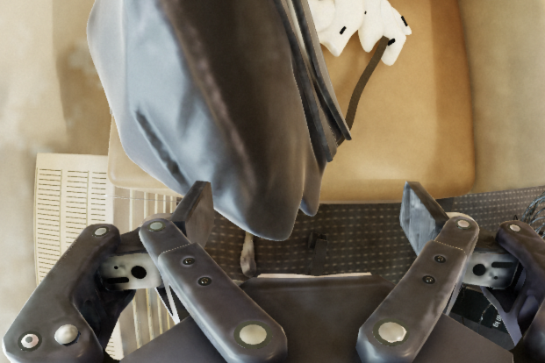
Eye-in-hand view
gripper aim correction toward the black backpack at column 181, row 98 (cm; count right and down as positive): (-7.8, -3.6)
TCP line-up move for the point at column 102, row 59 (cm; use signs: + is right and down): (-17.1, -6.6)
forward distance from the jaw tips along the gripper's axis to the black backpack (cm): 5.6
the point at column 14, row 300 up/down from approach axis (gripper frame) (cm; count down as positive): 17.9
camera-to-point at column 26, row 65 distance (cm): 29.0
tool-frame up/down offset to the point at column 26, row 65 (cm; count down as positive): -7.2
